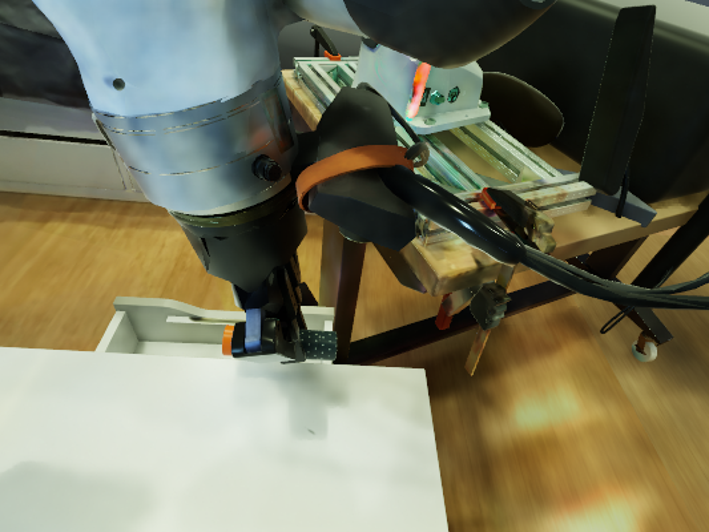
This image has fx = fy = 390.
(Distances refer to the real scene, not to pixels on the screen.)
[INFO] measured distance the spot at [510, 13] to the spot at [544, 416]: 127.3 centimetres
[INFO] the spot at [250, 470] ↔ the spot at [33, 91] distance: 160.8 centimetres
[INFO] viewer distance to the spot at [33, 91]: 133.5 centimetres
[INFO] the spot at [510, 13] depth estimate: 12.6 centimetres
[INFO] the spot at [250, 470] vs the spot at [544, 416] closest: The spot at [250, 470]
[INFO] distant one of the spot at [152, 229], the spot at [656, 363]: The spot at [152, 229]
